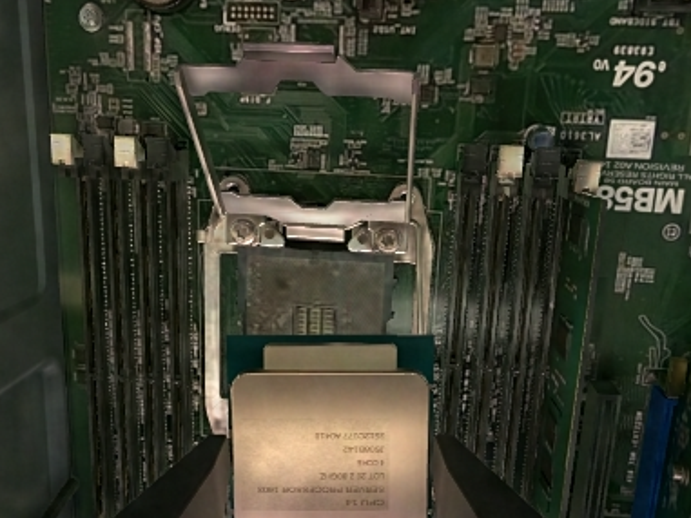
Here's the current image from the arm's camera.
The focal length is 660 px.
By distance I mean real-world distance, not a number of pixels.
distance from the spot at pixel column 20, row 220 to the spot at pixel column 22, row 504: 0.100 m
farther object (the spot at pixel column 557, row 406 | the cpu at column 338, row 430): The spot at pixel column 557, row 406
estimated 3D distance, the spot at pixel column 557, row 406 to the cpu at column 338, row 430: 0.091 m
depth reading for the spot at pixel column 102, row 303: 0.229 m
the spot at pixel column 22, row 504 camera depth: 0.227 m
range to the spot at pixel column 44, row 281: 0.224 m
